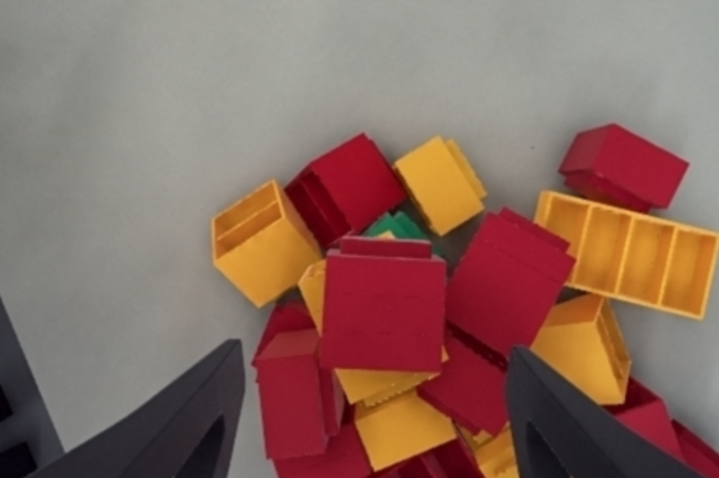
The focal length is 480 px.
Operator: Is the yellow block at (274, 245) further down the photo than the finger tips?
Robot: nope
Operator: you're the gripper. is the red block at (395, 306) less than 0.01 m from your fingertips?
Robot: nope
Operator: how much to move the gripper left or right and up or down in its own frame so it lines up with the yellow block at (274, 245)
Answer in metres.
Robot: left: 0.038 m, down: 0.014 m
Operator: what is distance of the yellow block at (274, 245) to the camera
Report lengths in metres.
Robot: 0.181 m
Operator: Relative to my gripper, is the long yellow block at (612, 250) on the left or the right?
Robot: right
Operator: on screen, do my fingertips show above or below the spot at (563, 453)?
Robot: above
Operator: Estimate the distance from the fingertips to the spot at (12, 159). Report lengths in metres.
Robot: 0.192 m
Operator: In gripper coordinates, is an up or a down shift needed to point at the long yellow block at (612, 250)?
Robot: down
